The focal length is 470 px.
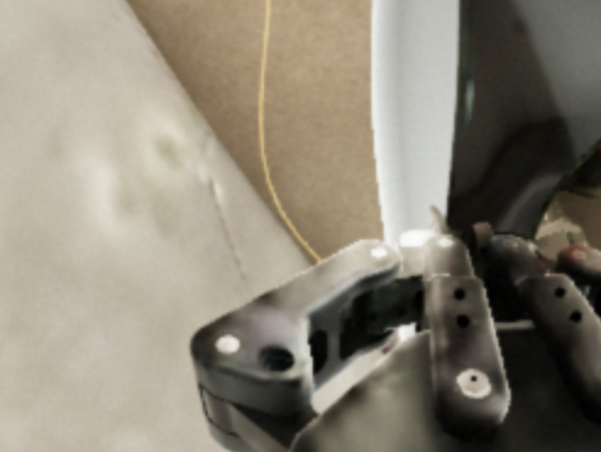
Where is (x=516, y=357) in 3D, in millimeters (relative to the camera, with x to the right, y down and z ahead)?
(41, 26, 83)

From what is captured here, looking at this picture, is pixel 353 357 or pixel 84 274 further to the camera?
pixel 84 274

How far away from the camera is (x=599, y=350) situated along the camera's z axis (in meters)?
0.072

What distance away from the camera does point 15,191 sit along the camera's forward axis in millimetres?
342

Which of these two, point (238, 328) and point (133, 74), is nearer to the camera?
point (238, 328)

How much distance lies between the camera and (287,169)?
0.850m

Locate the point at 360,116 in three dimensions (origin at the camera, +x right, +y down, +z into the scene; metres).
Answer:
(0.095, -0.177, 0.745)

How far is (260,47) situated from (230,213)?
275 millimetres

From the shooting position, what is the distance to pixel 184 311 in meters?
0.477

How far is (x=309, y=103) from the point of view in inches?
29.78

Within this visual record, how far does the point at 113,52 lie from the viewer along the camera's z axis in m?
0.532

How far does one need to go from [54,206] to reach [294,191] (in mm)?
541

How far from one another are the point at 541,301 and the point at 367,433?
0.045 metres

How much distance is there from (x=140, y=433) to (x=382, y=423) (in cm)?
34.8

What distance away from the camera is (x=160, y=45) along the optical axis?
75.9 cm

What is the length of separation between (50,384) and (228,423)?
0.933ft

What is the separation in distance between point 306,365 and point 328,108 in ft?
2.311

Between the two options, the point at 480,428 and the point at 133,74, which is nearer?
the point at 480,428

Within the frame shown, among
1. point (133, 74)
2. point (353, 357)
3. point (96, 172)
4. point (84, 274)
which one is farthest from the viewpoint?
point (133, 74)

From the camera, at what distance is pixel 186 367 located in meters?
0.442

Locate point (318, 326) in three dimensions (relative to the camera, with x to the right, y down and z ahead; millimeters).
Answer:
(4, 22, 101)

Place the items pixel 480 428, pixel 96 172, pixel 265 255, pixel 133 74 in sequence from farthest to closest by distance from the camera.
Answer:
pixel 265 255, pixel 133 74, pixel 96 172, pixel 480 428

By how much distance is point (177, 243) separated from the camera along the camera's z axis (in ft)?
1.687
